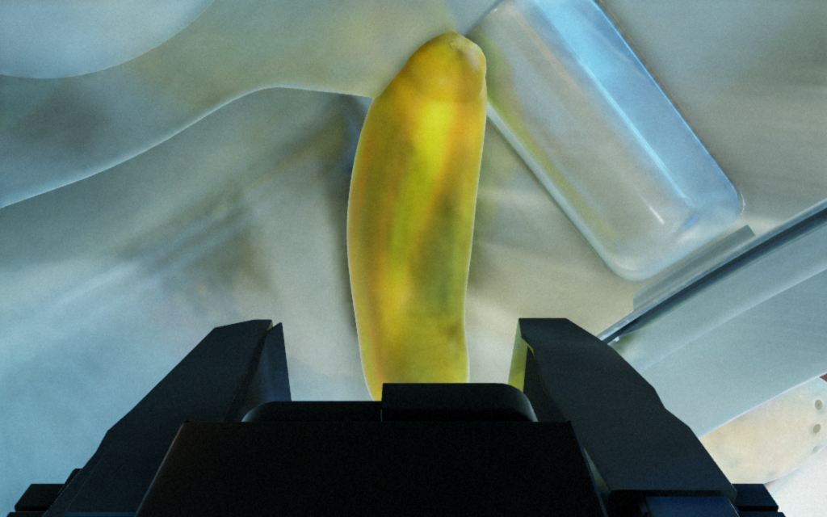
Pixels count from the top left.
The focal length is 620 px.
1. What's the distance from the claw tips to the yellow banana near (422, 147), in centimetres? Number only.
4.3
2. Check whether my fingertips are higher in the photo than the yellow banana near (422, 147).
no
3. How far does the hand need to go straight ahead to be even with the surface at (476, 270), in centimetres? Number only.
4.3
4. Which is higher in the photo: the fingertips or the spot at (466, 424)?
the fingertips
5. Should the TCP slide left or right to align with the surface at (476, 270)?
right
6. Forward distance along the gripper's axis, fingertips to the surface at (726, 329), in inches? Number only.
1.4
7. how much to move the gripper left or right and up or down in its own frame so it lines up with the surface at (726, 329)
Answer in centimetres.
right 8.1, down 1.2
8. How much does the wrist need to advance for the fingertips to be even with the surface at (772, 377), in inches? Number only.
1.2
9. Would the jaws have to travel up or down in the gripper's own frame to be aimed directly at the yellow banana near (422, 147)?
up
